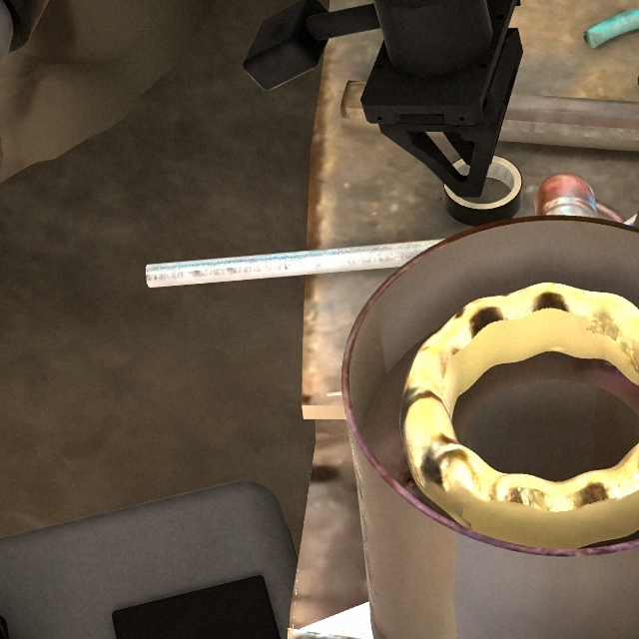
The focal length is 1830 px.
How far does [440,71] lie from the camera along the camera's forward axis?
95.6 centimetres

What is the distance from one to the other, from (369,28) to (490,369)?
221 millimetres

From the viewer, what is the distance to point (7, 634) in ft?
5.419

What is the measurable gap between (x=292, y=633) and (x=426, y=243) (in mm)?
257

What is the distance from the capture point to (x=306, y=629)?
91.3 centimetres

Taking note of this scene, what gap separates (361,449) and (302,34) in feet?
1.006

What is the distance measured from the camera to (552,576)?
2.403ft

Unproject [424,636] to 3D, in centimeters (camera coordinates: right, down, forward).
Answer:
(4.7, 14.1, 81.5)

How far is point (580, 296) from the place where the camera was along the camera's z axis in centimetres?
82.4

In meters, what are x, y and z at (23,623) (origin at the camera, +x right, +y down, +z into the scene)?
(-0.283, 0.290, 1.749)

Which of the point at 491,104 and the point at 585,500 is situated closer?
the point at 585,500

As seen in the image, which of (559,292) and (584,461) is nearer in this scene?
(559,292)

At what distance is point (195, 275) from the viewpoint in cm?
105.6

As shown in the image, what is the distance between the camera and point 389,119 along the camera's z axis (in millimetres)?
959

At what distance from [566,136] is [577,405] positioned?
268mm

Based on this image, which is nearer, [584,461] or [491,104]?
[584,461]

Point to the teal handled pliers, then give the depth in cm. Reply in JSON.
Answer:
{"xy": [607, 25], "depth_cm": 115.9}

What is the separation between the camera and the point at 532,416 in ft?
2.868
